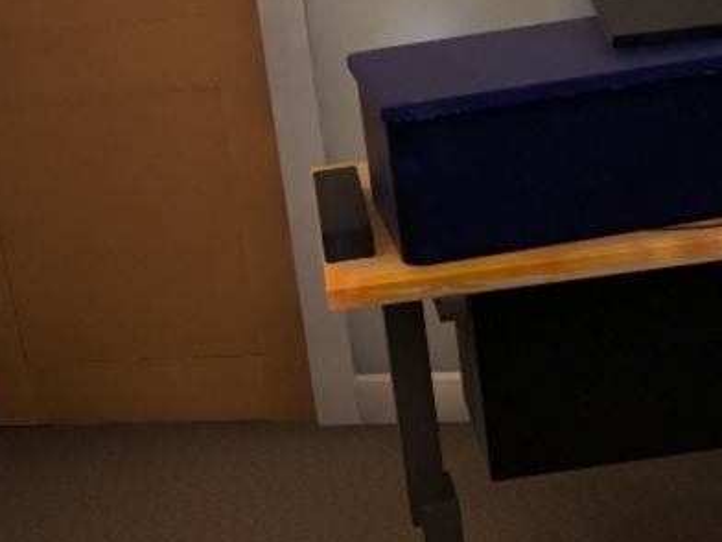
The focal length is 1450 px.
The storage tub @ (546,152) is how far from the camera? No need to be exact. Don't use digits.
One hundred eighty-eight centimetres

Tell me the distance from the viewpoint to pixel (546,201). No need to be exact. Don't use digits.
One hundred ninety centimetres

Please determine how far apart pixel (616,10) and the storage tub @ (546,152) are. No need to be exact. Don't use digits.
Thirty-six centimetres

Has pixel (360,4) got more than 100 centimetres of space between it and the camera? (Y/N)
Y

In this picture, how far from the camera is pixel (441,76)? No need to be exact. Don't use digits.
One hundred ninety-five centimetres

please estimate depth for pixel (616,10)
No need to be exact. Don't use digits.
Two hundred thirteen centimetres

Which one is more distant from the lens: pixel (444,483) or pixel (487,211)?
Pixel (444,483)

